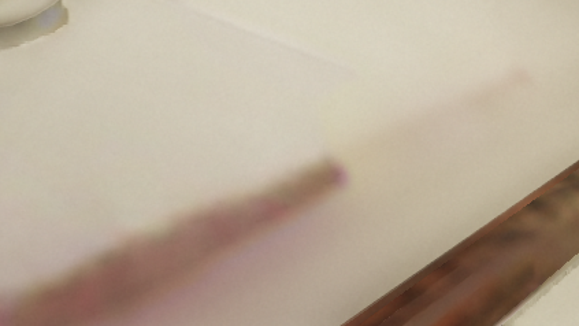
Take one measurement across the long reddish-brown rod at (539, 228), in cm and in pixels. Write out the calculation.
True span: about 1.9 cm
Endpoints: (520, 200), (567, 268)
Apparent span = sqrt((567 - 520)^2 + (268 - 200)^2) = 83 px
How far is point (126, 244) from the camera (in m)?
0.151
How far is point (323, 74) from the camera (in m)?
0.202
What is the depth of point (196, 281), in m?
0.152
